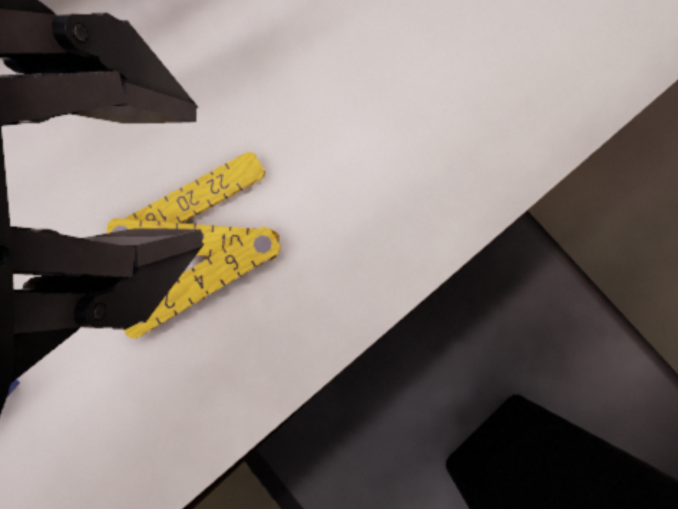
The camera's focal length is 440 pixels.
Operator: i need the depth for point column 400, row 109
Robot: Somewhere near 28.3 cm.
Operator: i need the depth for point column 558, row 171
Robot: Somewhere near 27.5 cm.
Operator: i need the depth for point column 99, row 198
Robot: Somewhere near 28.1 cm.
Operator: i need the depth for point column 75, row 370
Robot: Somewhere near 27.0 cm.
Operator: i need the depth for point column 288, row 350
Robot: Somewhere near 26.8 cm.
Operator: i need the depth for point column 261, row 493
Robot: Somewhere near 84.9 cm.
